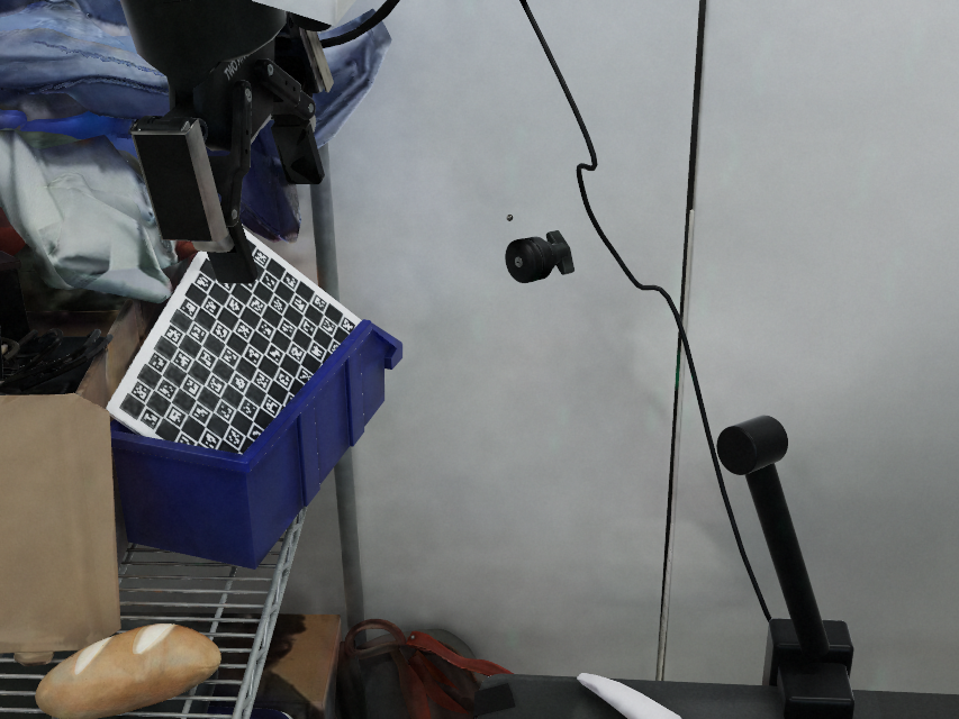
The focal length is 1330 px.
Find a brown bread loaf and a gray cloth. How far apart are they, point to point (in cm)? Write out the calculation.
Brown bread loaf: pixel (108, 683), depth ~ 103.2 cm
Gray cloth: pixel (37, 191), depth ~ 122.9 cm
Gap across the image ~ 42.4 cm
Depth gap = 122.9 - 103.2 = 19.7 cm
Total distance = sqrt(gap across the image**2 + depth gap**2) = sqrt(42.4**2 + 19.7**2) = 46.8 cm
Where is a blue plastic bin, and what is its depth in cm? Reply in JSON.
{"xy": [292, 448], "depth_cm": 124.2}
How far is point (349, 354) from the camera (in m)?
1.316
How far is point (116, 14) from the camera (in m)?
1.401
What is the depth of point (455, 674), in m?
1.855
